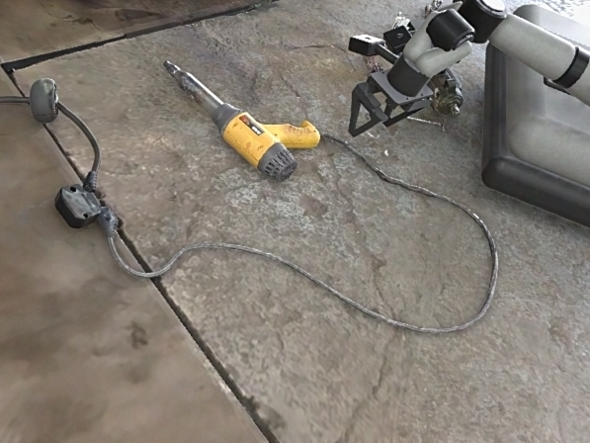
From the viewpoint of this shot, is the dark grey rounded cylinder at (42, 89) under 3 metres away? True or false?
true
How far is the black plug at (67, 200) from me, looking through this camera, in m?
1.14 metres
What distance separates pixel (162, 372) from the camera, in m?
1.05 metres
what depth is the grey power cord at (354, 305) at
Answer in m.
1.24 metres
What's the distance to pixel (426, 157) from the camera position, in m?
1.56 metres
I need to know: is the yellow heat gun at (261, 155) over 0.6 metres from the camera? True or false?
true
